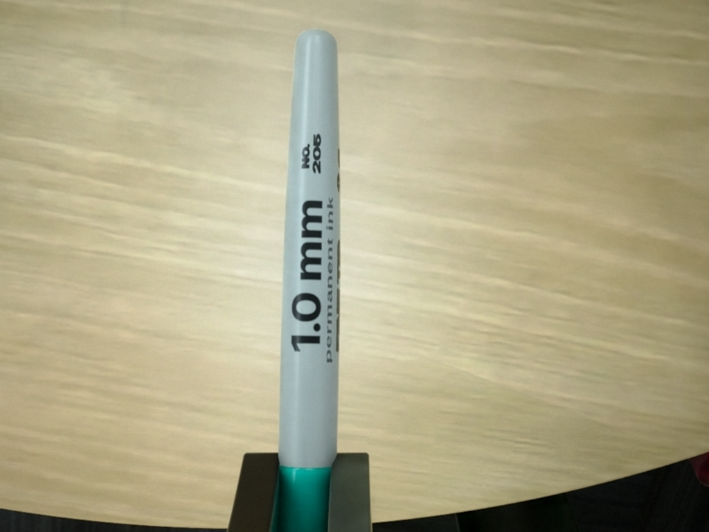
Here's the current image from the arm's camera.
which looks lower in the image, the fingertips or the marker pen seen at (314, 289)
The fingertips.
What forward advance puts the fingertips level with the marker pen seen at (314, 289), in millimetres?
8 millimetres.
